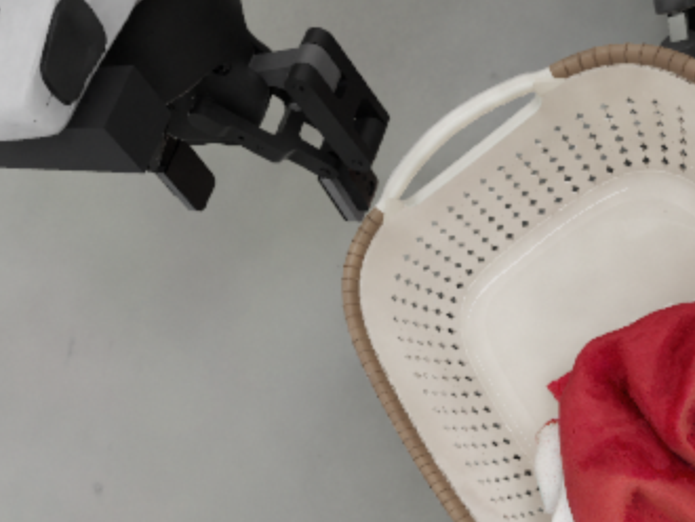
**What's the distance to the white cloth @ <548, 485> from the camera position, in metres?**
0.591 m

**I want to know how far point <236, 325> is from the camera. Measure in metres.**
0.772 m

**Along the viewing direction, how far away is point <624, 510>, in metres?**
0.531 m

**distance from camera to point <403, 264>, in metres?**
0.615 m

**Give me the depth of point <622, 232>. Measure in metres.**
0.665 m

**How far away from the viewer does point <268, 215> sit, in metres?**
0.780 m

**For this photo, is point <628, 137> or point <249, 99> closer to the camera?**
Point <249, 99>

